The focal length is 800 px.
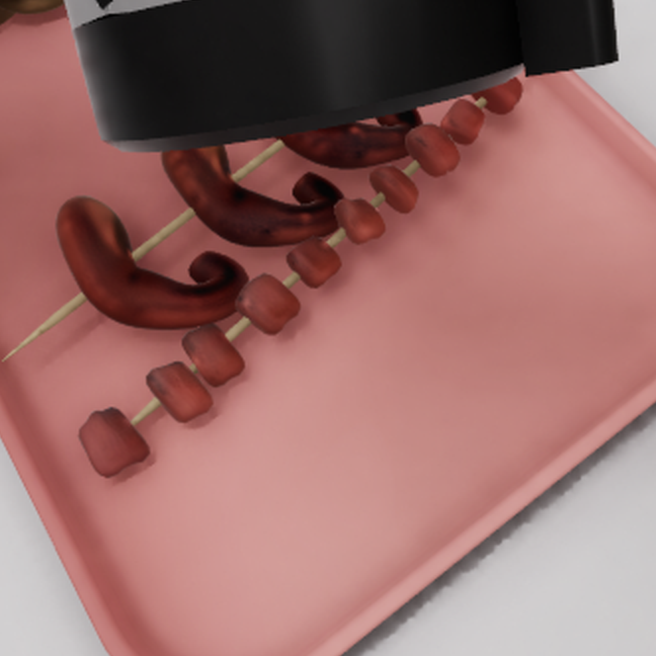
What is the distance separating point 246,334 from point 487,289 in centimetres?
7.5

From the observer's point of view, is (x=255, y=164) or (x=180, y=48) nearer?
(x=180, y=48)

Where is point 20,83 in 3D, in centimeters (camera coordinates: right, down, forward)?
(-10.9, -8.7, 28.2)

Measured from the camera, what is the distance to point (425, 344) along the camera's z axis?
0.790ft

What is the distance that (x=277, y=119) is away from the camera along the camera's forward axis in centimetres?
9.0

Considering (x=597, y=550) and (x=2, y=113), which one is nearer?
(x=597, y=550)

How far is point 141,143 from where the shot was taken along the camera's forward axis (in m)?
0.10

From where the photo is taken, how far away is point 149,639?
213mm

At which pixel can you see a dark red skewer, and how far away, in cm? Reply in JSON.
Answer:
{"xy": [206, 194], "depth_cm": 24.2}

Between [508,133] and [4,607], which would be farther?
[508,133]

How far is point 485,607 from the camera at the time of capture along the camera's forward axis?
0.22m

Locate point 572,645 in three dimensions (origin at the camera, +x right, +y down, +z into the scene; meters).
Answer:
(0.062, 0.079, 0.213)

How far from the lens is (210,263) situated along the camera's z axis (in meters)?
0.24

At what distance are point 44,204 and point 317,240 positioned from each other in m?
0.09

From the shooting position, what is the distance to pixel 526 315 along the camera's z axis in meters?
0.24

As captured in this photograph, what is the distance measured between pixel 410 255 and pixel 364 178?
3.3 centimetres

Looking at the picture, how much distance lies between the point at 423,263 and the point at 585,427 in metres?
0.07

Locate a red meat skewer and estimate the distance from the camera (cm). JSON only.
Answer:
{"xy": [184, 400], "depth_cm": 22.5}

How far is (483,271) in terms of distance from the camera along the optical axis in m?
0.25
